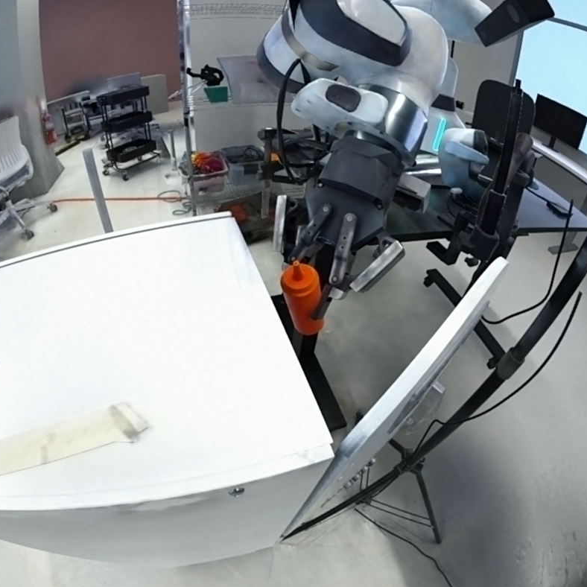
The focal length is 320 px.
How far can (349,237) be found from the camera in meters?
0.289

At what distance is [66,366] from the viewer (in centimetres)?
16.9

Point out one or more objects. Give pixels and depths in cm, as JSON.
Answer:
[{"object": "white panel", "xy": [419, 375], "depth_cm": 15.0}, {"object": "orange bottle", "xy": [304, 295], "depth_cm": 28.2}]

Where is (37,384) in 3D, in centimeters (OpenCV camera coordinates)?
(-16.3, 5.6, 15.5)

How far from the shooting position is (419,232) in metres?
0.471

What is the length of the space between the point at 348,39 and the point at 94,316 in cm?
30.1

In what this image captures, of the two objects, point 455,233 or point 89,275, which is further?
point 455,233

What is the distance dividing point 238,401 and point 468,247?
0.312 metres

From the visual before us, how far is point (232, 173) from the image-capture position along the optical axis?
185.4 cm

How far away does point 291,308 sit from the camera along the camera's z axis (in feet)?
1.018

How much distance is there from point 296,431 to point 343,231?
0.190 m

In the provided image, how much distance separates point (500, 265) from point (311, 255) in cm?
18.2

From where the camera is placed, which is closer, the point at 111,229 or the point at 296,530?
the point at 296,530

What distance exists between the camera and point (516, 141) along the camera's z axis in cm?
32.7

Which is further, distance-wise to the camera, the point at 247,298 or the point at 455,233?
the point at 455,233

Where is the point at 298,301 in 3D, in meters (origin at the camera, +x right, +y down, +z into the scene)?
(0.004, 0.007, 0.289)

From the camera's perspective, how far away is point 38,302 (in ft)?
0.683

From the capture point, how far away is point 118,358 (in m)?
0.180
